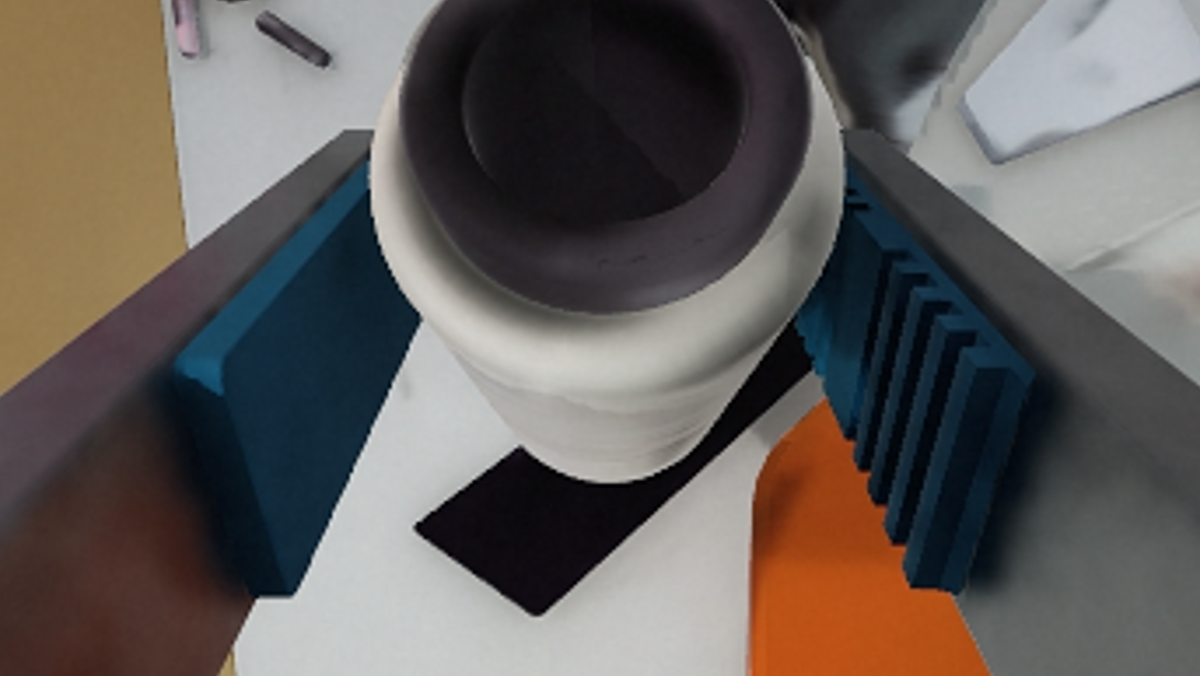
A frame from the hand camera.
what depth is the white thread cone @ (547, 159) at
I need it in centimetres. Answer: 8.5
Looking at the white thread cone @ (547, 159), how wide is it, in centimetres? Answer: 3.8
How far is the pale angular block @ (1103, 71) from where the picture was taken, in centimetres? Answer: 33.5
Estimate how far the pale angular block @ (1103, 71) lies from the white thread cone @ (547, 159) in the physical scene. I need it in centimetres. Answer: 36.2
